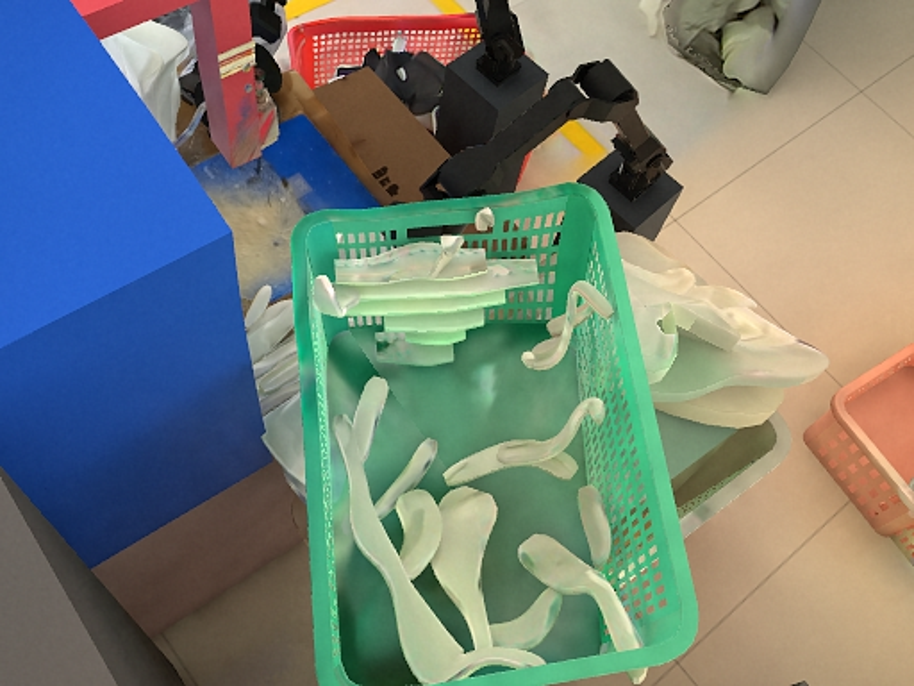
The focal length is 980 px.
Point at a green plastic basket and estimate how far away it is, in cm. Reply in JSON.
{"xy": [418, 456], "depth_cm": 128.5}
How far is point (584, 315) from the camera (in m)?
1.259
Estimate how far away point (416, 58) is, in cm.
248.2
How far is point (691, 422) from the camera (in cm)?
148.7
